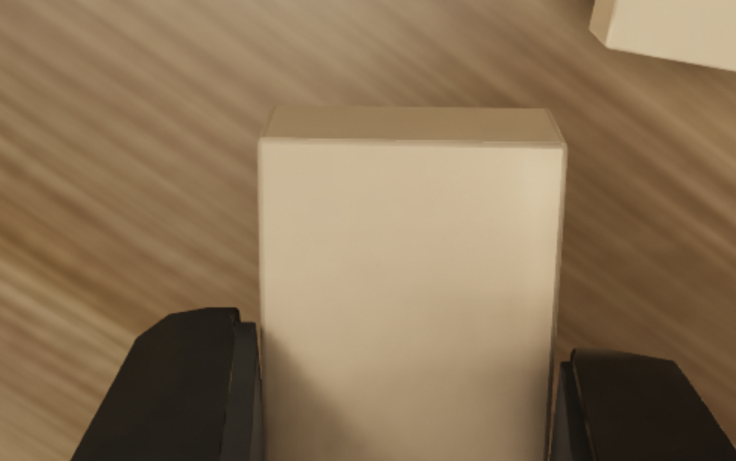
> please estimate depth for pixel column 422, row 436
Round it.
The depth is 5 inches.
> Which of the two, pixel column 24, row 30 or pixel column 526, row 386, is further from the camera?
Pixel column 24, row 30, I'd say.
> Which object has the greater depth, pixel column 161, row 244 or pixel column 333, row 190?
Pixel column 161, row 244, I'd say.
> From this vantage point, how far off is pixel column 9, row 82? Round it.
Roughly 8 inches.
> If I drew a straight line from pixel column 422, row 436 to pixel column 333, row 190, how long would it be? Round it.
It comes to 1 inch.
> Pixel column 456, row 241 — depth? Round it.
I'd estimate 5 inches.
